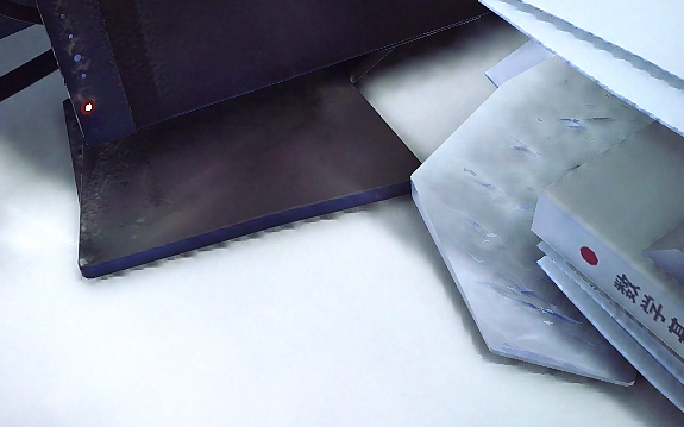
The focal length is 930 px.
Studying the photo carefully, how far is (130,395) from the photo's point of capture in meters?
0.334

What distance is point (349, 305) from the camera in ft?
1.183

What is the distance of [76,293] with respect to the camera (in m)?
0.368

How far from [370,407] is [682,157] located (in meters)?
0.144

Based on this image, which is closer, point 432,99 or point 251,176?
point 251,176

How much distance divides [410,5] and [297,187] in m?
0.094

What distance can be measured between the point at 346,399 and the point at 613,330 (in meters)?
0.096

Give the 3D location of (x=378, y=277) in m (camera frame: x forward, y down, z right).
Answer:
(0.370, 0.026, 0.015)

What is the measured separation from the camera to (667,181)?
1.079 feet

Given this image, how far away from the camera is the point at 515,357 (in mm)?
334

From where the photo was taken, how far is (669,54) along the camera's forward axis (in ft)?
0.876

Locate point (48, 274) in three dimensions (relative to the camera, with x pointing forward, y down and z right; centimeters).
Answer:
(37.6, 2.5, -11.9)

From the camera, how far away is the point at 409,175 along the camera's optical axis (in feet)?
1.288

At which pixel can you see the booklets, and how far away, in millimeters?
(575, 284), 331 millimeters

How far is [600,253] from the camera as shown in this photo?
1.032 feet

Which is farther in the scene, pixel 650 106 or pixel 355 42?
pixel 355 42

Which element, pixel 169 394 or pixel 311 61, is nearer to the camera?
pixel 169 394

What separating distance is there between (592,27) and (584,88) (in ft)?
0.451
